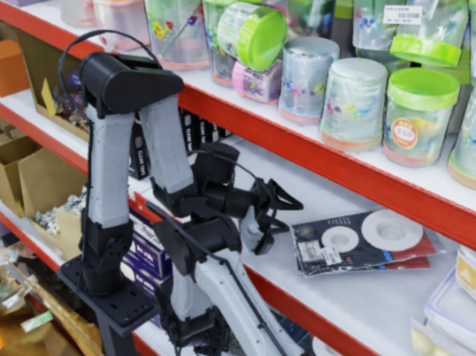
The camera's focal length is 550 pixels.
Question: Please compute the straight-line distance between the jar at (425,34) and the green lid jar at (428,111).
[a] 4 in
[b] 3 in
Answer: [a]

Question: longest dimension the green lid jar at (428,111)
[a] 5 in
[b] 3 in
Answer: [a]

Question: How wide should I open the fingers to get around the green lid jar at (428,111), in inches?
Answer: 3 in.

